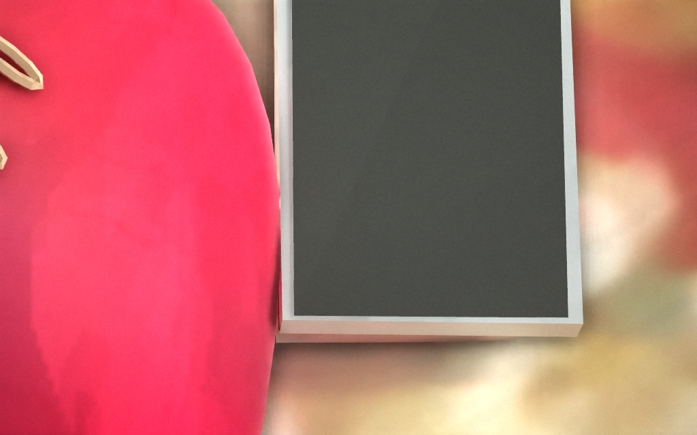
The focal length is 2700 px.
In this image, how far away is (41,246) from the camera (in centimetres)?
54.7

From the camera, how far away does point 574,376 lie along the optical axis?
59.9cm

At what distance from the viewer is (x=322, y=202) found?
0.594 metres

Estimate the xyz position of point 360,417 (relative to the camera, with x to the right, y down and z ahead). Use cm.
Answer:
(0.3, 4.4, 59.5)

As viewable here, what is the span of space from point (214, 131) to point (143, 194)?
0.081 ft

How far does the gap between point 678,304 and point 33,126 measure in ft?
0.504

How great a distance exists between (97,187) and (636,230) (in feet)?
0.429

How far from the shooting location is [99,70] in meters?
0.563

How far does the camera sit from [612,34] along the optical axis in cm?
63.3

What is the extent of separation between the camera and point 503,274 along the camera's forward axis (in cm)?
59.0

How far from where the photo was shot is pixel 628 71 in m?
0.629

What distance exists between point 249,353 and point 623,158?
0.342ft

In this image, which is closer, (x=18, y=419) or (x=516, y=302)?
(x=18, y=419)

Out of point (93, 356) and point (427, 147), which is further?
point (427, 147)

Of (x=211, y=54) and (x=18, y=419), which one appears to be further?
(x=211, y=54)

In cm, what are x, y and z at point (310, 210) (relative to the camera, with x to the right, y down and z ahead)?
(-0.8, -0.2, 59.2)

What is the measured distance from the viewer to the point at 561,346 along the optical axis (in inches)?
23.70

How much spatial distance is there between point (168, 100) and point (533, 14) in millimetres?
96

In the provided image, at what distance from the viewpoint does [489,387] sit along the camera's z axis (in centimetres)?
59.8

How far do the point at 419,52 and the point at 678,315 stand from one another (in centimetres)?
8.3

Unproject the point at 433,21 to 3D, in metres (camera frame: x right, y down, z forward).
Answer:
(0.019, -0.045, 0.614)
